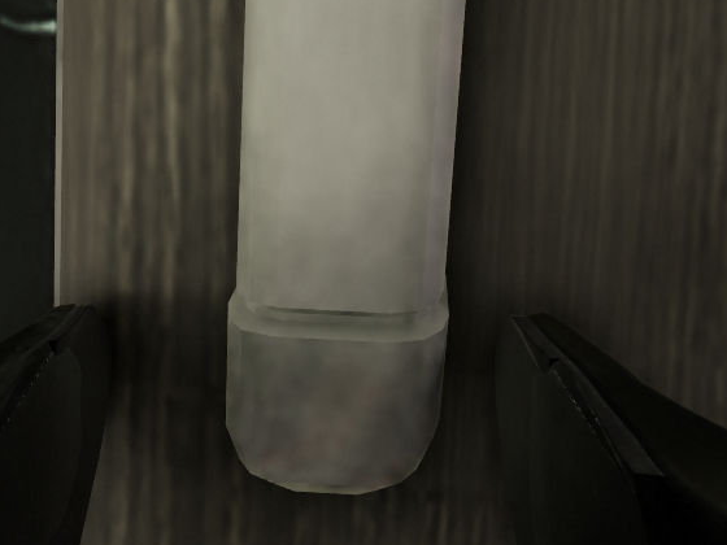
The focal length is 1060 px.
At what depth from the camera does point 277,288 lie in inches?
5.18

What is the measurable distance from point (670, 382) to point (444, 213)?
0.048 m

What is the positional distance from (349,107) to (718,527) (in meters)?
0.072

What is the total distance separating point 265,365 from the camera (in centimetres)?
13.1

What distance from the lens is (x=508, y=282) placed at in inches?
6.16

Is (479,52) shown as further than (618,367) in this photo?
Yes

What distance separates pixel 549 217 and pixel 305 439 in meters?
0.051

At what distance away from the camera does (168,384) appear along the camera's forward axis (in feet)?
0.522

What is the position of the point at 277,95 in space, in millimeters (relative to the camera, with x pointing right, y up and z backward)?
(-11, 22, -129)

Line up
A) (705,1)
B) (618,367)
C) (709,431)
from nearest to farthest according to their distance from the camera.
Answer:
(709,431)
(618,367)
(705,1)

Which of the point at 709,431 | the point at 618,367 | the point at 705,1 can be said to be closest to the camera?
the point at 709,431

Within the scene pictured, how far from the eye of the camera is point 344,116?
0.129 meters

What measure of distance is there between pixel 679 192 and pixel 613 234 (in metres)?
0.011

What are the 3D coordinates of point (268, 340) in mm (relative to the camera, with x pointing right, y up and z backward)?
(-12, -8, -131)

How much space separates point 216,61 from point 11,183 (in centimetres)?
4.1

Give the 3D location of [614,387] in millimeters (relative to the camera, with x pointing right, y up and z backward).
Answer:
(26, -12, -110)

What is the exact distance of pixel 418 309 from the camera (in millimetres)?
133

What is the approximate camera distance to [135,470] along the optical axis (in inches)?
6.32

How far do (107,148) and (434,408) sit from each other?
0.062m

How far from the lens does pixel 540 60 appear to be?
0.502 feet

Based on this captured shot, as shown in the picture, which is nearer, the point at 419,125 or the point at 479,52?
the point at 419,125

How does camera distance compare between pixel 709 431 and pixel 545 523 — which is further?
pixel 545 523

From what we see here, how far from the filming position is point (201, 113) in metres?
0.155
